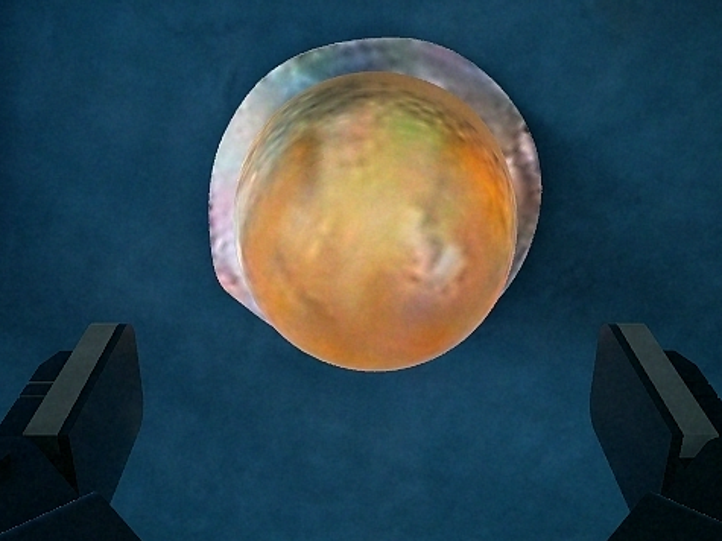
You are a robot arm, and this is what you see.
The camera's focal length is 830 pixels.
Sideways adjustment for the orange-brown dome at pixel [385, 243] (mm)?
5 millimeters right
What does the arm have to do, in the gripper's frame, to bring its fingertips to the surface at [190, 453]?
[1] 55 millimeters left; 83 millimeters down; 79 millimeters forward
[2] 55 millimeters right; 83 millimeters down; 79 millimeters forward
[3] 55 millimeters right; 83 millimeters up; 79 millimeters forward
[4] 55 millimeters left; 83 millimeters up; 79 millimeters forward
[1]
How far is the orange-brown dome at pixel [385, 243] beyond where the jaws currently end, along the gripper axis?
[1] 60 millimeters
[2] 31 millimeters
[2]
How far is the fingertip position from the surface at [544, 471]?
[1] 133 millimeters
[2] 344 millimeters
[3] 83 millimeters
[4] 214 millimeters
[1]
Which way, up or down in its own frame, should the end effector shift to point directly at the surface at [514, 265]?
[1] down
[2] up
[1]
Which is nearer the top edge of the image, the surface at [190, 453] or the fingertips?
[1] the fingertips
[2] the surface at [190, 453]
[1]
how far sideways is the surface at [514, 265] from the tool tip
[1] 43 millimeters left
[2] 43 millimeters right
[2]
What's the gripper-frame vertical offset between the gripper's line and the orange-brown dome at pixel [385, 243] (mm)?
10 millimeters up
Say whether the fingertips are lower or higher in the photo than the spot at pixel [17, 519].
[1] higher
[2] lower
[1]
